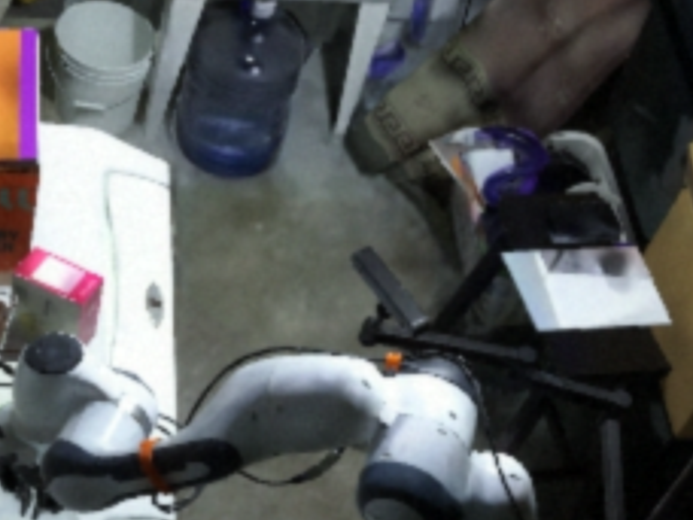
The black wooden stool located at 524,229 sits 3.18 m from the camera.
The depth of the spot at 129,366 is 2.48 m.
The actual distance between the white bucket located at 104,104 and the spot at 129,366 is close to 1.53 m.
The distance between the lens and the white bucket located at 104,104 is 3.88 m.
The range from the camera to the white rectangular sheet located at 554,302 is 3.06 m.
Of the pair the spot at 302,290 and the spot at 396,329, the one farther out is the spot at 302,290.
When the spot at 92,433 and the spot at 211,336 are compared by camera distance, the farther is the spot at 211,336.
